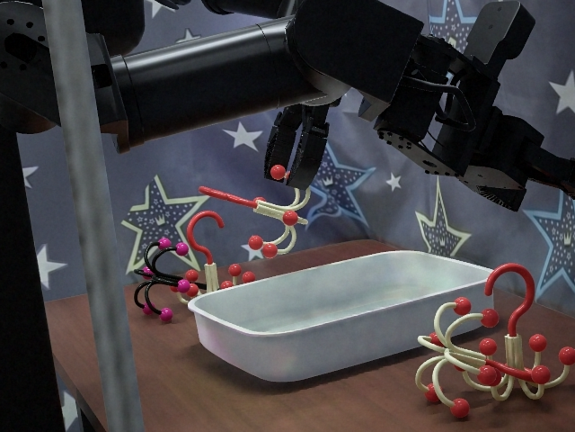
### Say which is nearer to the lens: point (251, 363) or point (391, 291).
Point (251, 363), it seems.

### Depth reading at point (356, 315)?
1.34 meters, roughly.

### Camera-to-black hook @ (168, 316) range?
Looks like 1.65 meters.

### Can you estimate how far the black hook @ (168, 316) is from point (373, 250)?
That's roughly 0.43 meters.

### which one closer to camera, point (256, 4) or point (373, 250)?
Point (256, 4) is in front.

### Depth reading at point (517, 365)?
About 1.23 meters from the camera.

